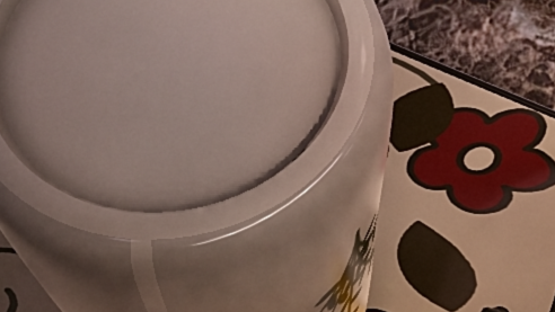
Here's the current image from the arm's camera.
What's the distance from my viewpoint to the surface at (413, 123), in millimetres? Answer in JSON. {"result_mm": 260}
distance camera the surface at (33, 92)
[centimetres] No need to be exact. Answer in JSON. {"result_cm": 12}
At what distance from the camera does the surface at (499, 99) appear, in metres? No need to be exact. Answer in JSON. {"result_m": 0.26}
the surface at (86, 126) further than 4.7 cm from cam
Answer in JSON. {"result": true}
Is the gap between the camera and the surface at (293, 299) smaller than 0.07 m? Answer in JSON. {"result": false}
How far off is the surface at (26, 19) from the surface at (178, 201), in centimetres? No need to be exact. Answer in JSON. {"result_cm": 4}
